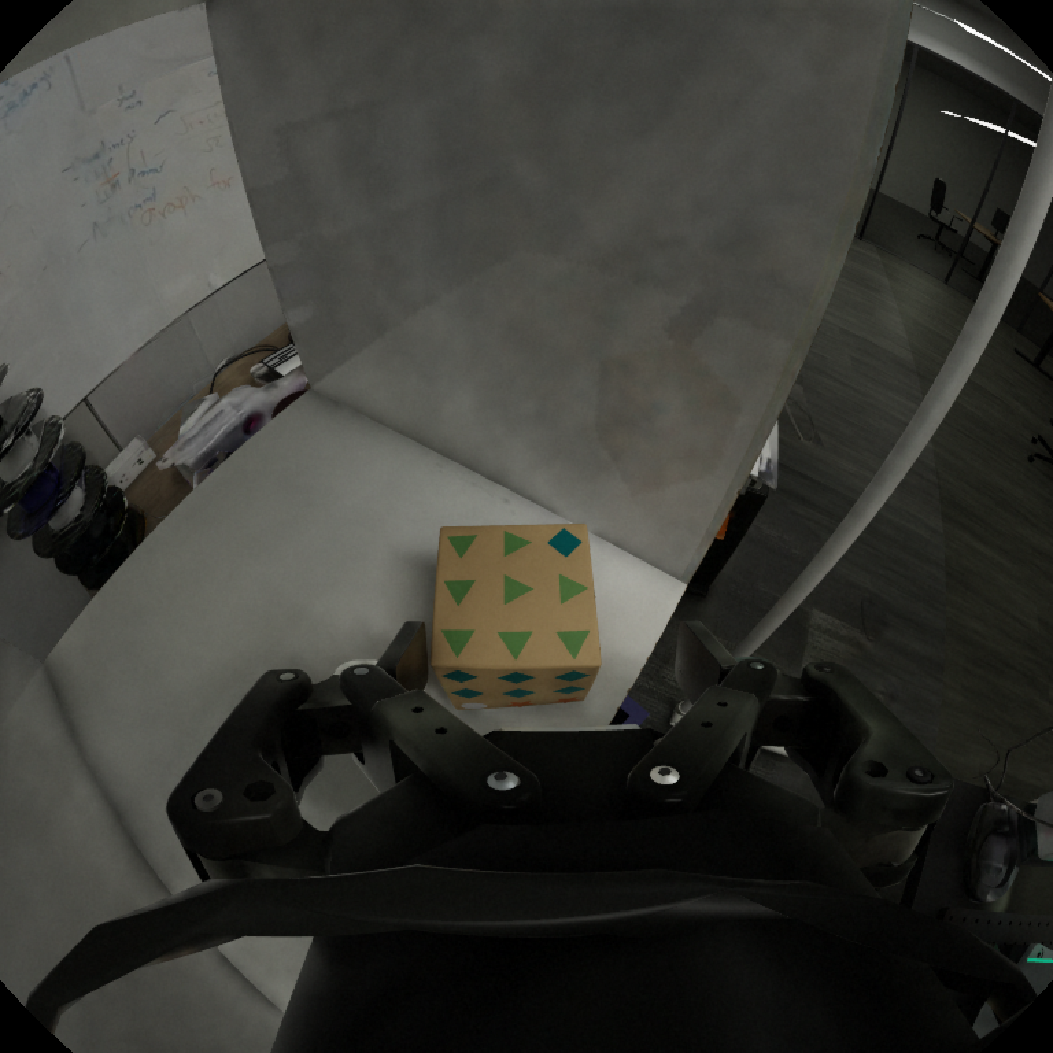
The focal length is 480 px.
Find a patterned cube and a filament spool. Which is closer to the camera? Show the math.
Patterned cube: pixel (521, 617), depth ≈ 16.1 cm
Filament spool: pixel (23, 447), depth ≈ 42.6 cm
Comparison: 16.1 < 42.6
Answer: patterned cube
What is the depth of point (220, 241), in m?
0.794
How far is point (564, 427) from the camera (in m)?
0.204
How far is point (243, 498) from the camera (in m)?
0.267
